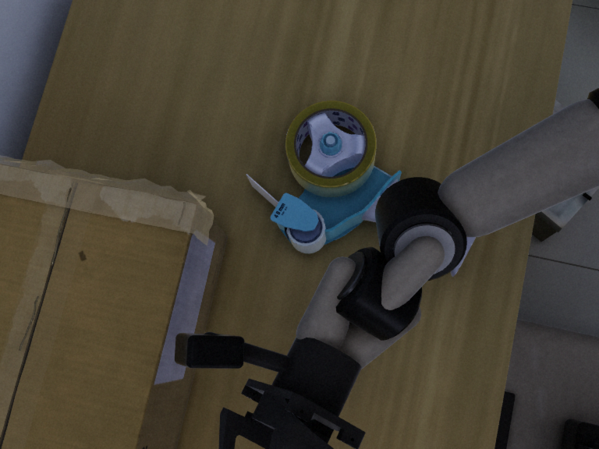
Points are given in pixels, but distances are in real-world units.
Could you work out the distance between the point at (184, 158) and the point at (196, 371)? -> 9.7 inches
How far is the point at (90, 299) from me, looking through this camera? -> 24.4 inches
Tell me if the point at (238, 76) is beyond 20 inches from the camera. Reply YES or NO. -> YES
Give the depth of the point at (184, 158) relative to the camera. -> 31.9 inches
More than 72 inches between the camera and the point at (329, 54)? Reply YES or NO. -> NO
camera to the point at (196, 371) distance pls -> 29.8 inches
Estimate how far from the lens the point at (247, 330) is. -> 30.0 inches
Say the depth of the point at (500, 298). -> 29.5 inches
